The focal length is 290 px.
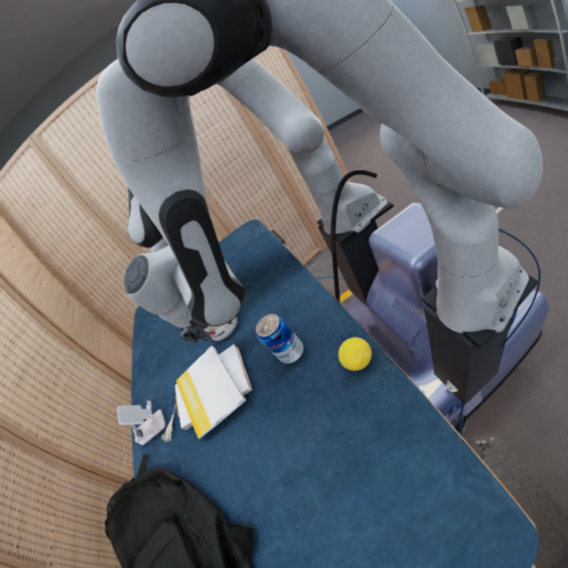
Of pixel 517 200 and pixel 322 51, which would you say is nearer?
pixel 322 51

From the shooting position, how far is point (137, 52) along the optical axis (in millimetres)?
140

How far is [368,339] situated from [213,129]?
137.9cm

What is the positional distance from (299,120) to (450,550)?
0.856 m

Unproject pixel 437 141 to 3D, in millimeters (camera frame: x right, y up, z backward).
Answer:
(152, 141, -240)

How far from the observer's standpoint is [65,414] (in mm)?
880

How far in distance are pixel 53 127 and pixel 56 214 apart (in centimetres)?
47.0

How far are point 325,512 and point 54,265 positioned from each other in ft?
5.686

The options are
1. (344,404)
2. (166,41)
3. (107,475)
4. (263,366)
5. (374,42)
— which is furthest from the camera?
(107,475)

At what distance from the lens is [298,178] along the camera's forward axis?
5.908ft

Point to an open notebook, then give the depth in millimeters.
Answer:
[239, 378], 656 millimeters

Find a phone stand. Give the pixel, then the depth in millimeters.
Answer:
(153, 424), 684 millimeters

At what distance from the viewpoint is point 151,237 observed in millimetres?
661

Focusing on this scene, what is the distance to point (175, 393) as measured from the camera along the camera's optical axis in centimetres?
74.1

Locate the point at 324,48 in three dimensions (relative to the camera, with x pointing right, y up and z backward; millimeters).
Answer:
(34, 199, -190)

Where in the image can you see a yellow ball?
[361,356]

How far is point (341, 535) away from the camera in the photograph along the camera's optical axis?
337 millimetres

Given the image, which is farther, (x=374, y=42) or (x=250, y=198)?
(x=250, y=198)

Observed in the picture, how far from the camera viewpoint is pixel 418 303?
27.87 inches

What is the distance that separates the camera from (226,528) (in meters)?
0.398
